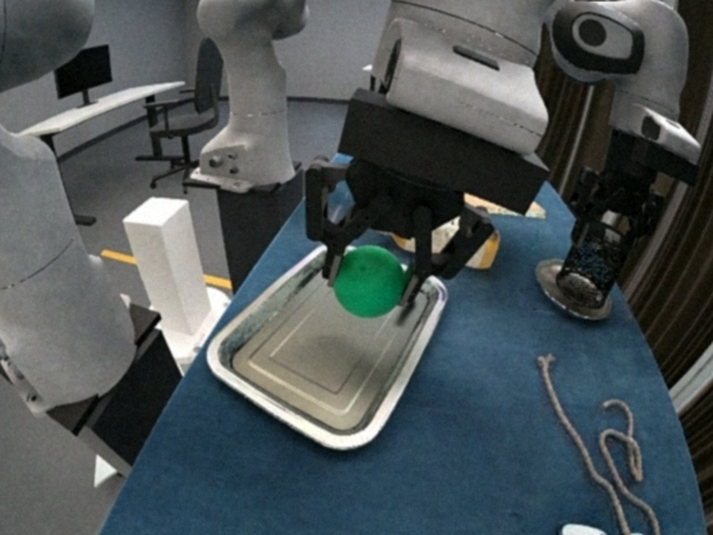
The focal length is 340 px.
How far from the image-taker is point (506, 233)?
0.575m

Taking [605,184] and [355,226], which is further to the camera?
[605,184]

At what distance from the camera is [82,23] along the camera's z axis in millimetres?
167

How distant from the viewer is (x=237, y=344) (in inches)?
12.80

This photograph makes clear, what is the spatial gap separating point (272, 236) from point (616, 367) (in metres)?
0.638

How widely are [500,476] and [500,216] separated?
502 millimetres

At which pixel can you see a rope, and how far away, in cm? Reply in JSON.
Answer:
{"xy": [640, 503], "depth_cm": 19.1}

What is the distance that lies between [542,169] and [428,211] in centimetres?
9.4

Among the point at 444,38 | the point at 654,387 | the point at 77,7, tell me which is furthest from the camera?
the point at 654,387

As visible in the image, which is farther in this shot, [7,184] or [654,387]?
[654,387]

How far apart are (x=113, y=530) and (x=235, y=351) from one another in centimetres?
21.1

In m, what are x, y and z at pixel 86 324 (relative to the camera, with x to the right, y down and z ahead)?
(-0.239, 0.050, 0.235)

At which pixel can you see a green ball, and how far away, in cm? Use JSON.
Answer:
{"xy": [366, 271], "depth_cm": 26.2}

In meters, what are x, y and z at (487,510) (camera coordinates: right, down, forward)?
(0.108, 0.194, 0.214)

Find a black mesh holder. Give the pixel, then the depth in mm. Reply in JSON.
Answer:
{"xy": [619, 245], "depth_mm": 356}

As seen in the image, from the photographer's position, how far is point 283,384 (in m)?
0.300

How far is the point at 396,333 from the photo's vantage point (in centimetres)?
36.4

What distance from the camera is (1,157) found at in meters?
0.129

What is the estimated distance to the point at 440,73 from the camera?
4.19 inches

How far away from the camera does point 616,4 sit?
0.224m
